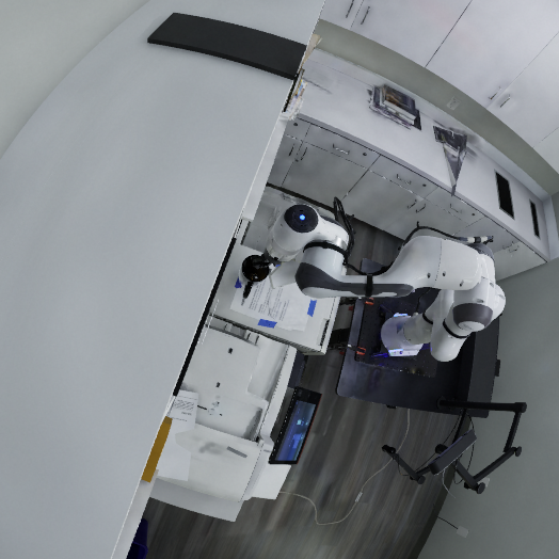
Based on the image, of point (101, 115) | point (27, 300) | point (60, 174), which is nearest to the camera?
point (27, 300)

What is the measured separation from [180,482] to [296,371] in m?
0.640

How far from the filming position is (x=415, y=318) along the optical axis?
1090 mm

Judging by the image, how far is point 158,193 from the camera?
0.947ft

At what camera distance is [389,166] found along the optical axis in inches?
69.41

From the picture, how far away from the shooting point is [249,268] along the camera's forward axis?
42.69 inches

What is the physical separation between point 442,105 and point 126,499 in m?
2.463

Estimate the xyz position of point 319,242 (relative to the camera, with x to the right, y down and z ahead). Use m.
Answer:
(0.089, -0.080, 0.682)

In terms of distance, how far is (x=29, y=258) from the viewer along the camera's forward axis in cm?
23.8

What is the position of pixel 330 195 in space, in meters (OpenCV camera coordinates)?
(0.383, -0.608, 2.234)

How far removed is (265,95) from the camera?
1.168 ft

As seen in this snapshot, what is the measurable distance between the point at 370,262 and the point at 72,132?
1.278 metres

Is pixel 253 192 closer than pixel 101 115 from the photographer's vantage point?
No

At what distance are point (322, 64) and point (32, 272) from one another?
7.088 ft

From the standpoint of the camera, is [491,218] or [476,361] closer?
[476,361]

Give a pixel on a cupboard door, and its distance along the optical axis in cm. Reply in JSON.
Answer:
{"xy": [484, 64], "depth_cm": 111.4}

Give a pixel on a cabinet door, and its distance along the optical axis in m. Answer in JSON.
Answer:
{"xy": [313, 177], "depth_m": 2.090}

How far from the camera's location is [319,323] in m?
1.146

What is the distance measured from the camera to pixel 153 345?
0.834ft

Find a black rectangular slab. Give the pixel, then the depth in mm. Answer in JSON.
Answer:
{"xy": [236, 37], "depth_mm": 367}
